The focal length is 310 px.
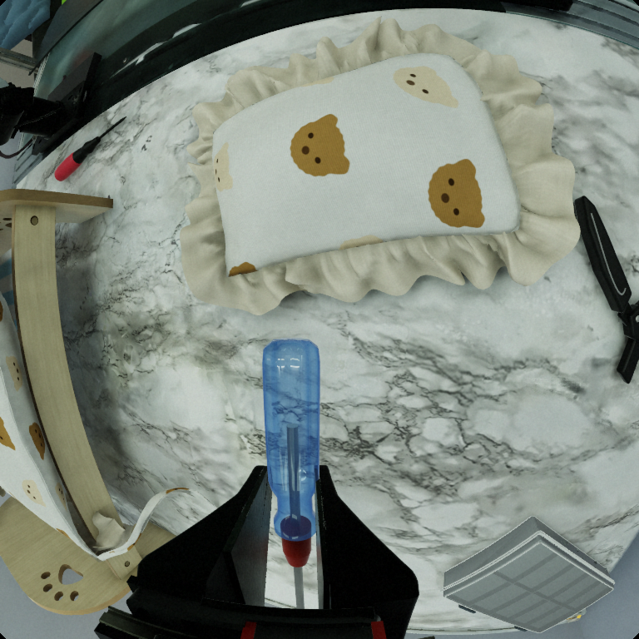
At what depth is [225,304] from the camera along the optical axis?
0.727 ft

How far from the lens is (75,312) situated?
346 mm

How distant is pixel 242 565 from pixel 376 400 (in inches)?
6.74

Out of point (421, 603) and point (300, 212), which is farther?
point (421, 603)

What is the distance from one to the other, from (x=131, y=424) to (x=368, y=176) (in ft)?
1.287

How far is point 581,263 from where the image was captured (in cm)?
16.5

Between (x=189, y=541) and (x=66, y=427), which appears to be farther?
(x=66, y=427)

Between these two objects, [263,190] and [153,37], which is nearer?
[263,190]

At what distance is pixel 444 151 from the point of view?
0.134 meters

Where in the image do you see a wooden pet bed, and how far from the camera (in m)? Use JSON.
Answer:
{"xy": [78, 475], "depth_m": 0.243}

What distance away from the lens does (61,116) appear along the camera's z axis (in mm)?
292

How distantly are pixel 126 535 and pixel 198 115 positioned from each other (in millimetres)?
468

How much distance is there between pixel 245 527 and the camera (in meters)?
0.082

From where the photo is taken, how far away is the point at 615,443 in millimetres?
166

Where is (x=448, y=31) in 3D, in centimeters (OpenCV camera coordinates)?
(10.6, -23.8, 15.9)

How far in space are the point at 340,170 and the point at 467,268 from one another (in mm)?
94

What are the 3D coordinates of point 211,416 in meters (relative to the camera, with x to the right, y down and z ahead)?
(-0.107, 0.097, 0.284)

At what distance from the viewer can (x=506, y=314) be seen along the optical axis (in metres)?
0.190

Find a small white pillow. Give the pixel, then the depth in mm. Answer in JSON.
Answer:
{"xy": [476, 175], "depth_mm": 136}
